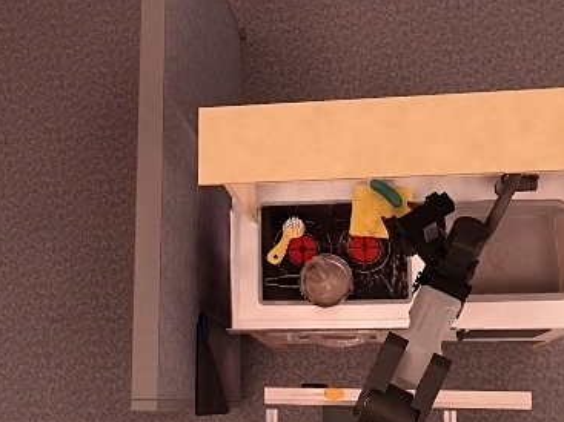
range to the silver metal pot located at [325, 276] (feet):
5.2
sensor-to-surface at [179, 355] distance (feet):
4.8
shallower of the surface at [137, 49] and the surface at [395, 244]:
surface at [395, 244]
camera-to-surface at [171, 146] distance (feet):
4.8
